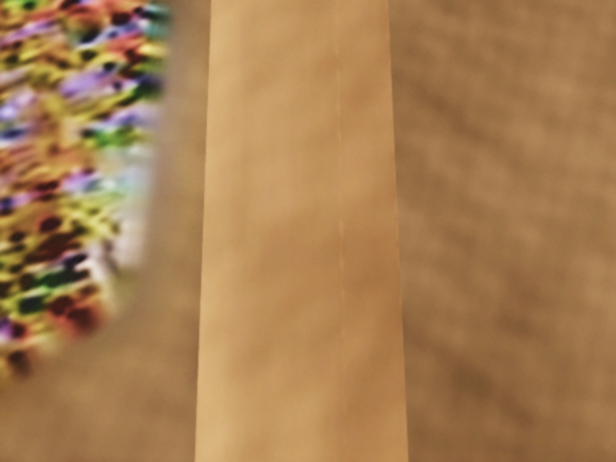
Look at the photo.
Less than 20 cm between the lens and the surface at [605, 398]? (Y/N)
Y

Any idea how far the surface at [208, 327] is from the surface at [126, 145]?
Close to 8.8 cm.

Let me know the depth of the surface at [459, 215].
Close to 16.9 cm.

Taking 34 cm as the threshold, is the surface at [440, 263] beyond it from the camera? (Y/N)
N

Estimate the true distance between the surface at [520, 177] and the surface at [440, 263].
It comes to 3.5 cm.

